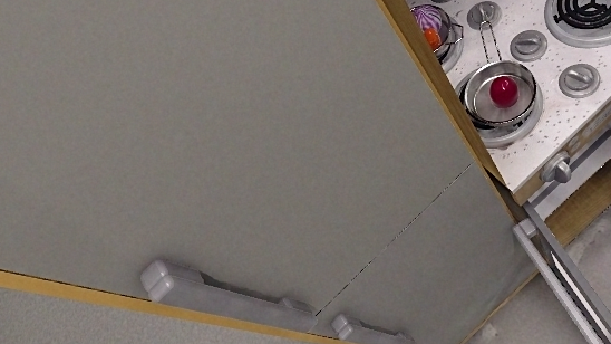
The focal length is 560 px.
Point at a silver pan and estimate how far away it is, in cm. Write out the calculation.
Pixel: (478, 88)
Edge pixels: (477, 70), (536, 84)
Span in the image = √((536 - 477)² + (84 - 70)²) = 61 px
Physical span ≈ 8.5 cm
Depth = focal length · physical span / span in the image = 560 · 8.5 / 61 = 78.0 cm
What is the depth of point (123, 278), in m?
0.417
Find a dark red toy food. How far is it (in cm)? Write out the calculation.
Pixel: (498, 89)
Edge pixels: (504, 75), (504, 108)
Span in the image = 108 - 75 = 33 px
Physical span ≈ 4.7 cm
Depth = focal length · physical span / span in the image = 560 · 4.7 / 33 = 79.8 cm
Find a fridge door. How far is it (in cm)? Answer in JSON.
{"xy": [459, 286], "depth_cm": 92.5}
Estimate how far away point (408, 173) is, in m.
0.575
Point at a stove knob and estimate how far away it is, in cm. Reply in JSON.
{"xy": [574, 77], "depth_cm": 77.7}
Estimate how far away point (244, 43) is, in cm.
34.5
